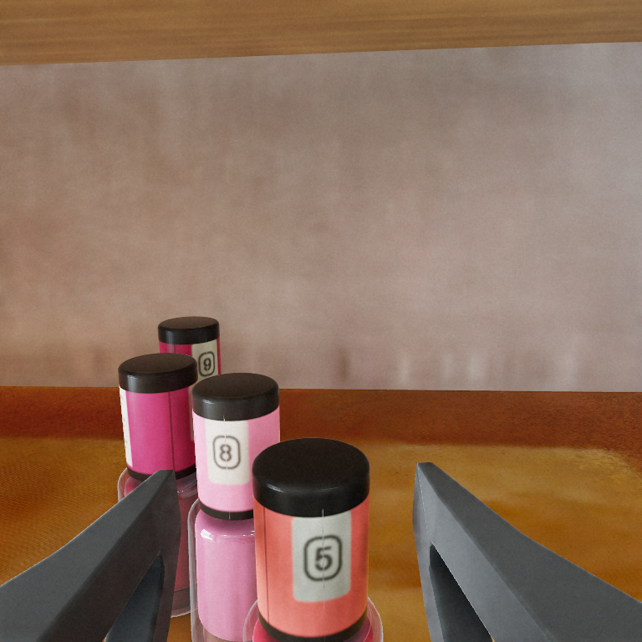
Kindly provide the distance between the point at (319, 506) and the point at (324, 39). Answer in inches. ~11.0 inches.
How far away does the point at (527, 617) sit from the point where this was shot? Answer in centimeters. ~6.3 centimeters.
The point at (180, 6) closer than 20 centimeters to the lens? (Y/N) N.
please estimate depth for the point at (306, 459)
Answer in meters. ~0.115 meters.
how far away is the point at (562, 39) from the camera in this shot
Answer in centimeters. ~33.4 centimeters.
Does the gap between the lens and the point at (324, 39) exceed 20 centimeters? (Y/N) Y.
